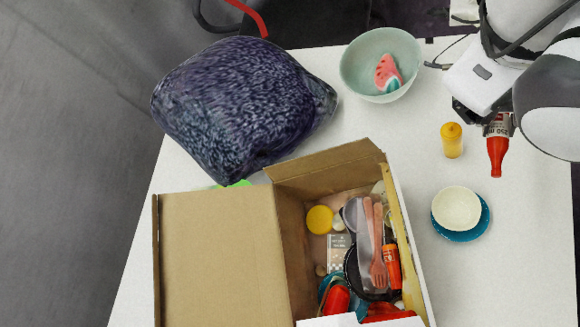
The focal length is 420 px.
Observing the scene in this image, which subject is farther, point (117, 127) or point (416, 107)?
point (117, 127)

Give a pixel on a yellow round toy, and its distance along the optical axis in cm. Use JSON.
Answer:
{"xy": [323, 215], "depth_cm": 83.3}

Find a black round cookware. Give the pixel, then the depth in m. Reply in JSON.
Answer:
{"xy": [352, 277], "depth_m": 0.755}

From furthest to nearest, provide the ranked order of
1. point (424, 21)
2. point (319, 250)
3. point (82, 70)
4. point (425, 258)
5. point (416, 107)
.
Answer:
point (424, 21), point (82, 70), point (416, 107), point (319, 250), point (425, 258)

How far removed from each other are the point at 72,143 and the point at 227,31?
0.71 metres

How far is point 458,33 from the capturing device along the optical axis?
70.06 inches

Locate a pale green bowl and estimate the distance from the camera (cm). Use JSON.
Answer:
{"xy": [354, 78], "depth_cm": 92.0}

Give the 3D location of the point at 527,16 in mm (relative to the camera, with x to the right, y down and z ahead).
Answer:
(207, -128, 366)

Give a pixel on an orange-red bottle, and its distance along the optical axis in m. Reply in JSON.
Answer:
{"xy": [393, 255], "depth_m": 0.726}

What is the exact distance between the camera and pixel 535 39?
0.39 meters

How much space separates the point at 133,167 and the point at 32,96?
38.6 cm

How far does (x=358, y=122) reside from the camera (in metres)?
0.92

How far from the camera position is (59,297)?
112.8 centimetres

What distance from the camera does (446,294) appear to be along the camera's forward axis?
2.393 ft

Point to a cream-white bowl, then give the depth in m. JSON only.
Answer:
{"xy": [449, 202], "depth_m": 0.775}

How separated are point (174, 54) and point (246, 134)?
902mm

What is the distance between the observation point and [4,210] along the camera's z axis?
985mm

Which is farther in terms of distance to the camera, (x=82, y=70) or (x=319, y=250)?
(x=82, y=70)

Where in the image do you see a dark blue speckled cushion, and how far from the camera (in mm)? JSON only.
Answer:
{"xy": [249, 85], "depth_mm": 842}

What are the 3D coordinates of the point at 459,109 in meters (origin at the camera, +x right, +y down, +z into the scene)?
(0.230, -0.073, 0.569)

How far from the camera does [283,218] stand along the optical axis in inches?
28.69

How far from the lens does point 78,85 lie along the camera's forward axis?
1161 millimetres

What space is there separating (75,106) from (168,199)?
0.63 m
